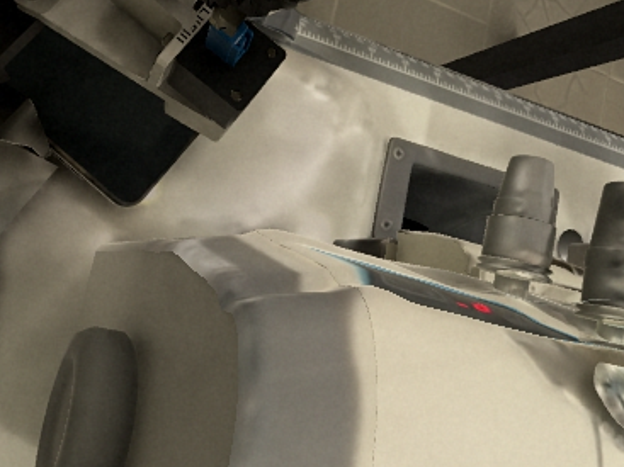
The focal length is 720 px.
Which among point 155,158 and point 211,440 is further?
point 155,158

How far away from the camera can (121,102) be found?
36.0 cm

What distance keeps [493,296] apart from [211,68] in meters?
0.123

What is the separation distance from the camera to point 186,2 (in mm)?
265

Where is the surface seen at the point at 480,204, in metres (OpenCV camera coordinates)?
(0.115, -0.022, 0.506)

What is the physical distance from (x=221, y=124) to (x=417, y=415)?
136 millimetres

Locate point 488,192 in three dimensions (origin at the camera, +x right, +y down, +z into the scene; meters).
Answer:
(0.116, -0.029, 0.486)

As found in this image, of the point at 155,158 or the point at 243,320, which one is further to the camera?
the point at 155,158

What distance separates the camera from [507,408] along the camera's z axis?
0.182m

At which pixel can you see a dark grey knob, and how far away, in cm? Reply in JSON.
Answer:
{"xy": [616, 252], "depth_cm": 24.4}

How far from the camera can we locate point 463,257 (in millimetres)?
331

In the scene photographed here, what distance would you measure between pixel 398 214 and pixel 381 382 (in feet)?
0.933

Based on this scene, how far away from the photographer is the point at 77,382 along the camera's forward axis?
23.0cm

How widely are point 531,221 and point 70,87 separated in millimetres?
228

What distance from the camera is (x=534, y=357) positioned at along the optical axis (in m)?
0.197

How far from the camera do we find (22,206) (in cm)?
34.7

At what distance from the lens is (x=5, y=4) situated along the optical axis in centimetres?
25.3
